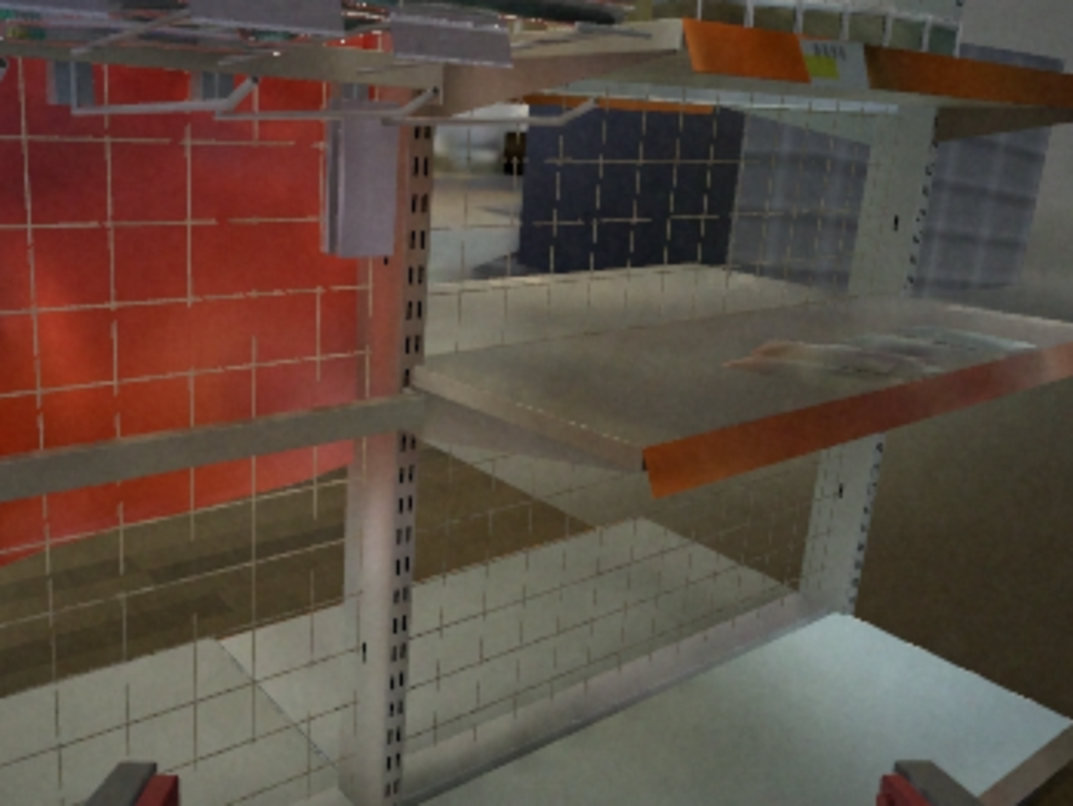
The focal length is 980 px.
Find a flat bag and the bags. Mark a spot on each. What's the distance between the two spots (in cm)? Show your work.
Flat bag: at (886, 364), depth ≈ 95.1 cm
Bags: at (754, 364), depth ≈ 95.1 cm
Offset in the image plane ≈ 12.9 cm
Depth offset = 95.1 − 95.1 = 0.0 cm
Distance = √(offset in the image plane² + depth offset²) = √(12.9² + 0.0²) = 12.9 cm
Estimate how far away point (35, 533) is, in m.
0.822
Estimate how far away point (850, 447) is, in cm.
152.4
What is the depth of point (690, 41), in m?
0.633
